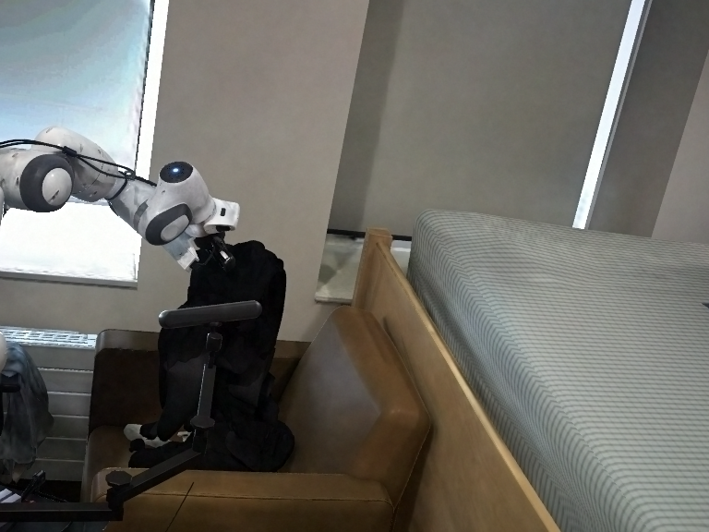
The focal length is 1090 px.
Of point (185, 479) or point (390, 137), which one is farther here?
point (390, 137)

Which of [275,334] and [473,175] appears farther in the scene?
[473,175]

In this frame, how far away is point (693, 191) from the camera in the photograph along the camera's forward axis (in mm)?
3418

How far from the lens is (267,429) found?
2.785m

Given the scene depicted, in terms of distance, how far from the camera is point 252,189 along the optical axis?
311.6 centimetres

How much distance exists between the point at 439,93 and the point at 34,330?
4.764 ft

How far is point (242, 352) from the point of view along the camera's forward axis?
2621 mm

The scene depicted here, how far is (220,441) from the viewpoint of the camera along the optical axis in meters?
2.784

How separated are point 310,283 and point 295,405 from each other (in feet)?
1.550

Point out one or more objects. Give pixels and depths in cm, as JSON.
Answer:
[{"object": "grey-blue cloth", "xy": [14, 453], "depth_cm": 273.6}]

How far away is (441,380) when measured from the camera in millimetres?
2566

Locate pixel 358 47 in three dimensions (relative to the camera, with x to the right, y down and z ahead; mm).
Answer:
(11, -602, 3010)

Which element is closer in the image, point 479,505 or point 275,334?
point 479,505

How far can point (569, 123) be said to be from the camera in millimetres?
3639

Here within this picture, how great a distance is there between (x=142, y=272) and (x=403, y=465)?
40.67 inches

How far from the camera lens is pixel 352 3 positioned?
2.957 m

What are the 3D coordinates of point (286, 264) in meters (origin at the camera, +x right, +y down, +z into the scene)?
(-0.201, -0.004, 3.233)

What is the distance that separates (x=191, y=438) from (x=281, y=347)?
0.455 m
